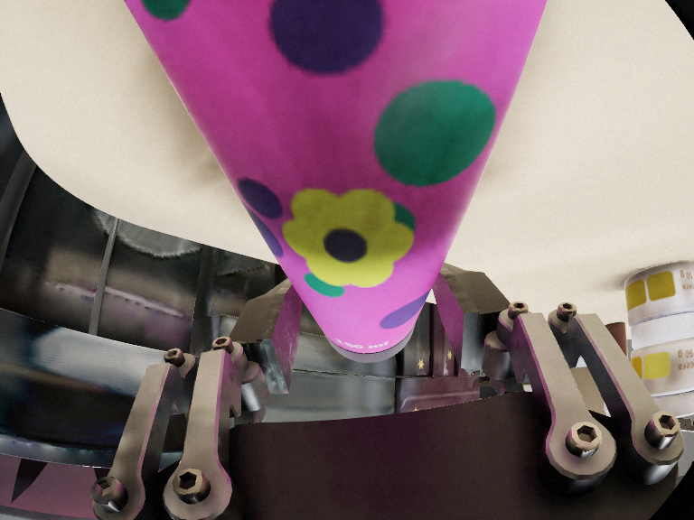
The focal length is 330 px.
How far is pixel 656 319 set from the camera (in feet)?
0.47

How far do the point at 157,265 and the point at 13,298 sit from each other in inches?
4.52

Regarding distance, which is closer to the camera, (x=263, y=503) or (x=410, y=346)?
(x=263, y=503)

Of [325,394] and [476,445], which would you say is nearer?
[476,445]

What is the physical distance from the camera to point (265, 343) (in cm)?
8.4

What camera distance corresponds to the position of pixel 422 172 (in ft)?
0.20

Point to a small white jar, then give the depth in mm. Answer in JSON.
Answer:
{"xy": [661, 292], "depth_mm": 142}

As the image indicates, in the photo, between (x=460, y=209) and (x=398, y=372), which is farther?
(x=398, y=372)

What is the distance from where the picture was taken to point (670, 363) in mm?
125

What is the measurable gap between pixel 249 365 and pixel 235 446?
3.3cm

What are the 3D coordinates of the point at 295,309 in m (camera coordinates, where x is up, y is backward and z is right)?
(-0.018, -0.121, -0.019)

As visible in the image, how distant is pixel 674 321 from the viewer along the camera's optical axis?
0.13 m

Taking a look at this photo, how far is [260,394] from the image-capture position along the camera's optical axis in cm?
7.8

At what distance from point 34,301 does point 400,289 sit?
0.22m

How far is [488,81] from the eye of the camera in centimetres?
4.7

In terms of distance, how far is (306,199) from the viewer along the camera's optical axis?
0.07 meters

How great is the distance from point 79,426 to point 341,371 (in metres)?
0.22

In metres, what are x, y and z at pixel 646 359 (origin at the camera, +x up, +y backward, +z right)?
(-0.063, -0.142, 0.190)
